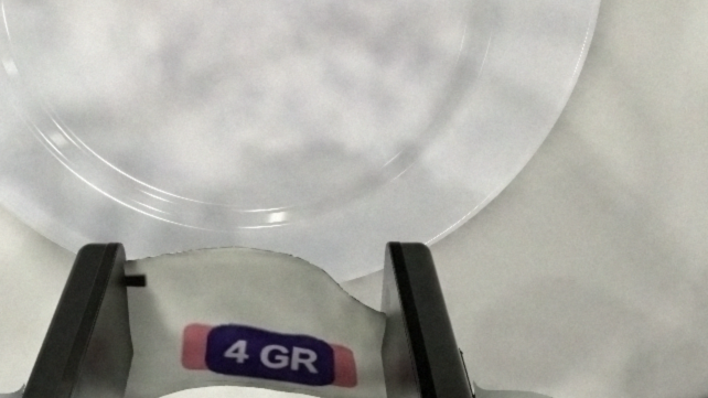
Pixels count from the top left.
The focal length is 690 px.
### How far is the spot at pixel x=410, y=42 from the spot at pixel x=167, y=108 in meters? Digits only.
0.073

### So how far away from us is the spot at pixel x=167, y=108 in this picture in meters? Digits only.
0.202

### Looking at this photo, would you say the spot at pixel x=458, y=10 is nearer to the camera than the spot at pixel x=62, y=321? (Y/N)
N.

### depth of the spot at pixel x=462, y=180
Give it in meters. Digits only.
0.216

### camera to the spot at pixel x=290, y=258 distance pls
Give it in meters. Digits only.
0.101

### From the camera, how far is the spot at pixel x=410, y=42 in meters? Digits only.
0.196

